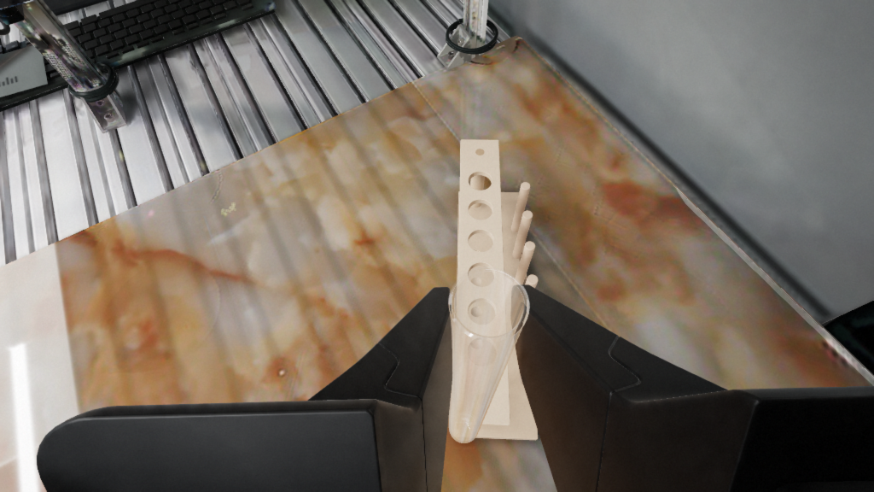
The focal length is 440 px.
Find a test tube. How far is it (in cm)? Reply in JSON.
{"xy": [489, 316], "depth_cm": 11.4}
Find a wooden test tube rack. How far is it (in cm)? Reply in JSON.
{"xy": [484, 241], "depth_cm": 42.8}
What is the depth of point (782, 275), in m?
0.42
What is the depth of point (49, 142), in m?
0.52
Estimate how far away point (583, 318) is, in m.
0.08
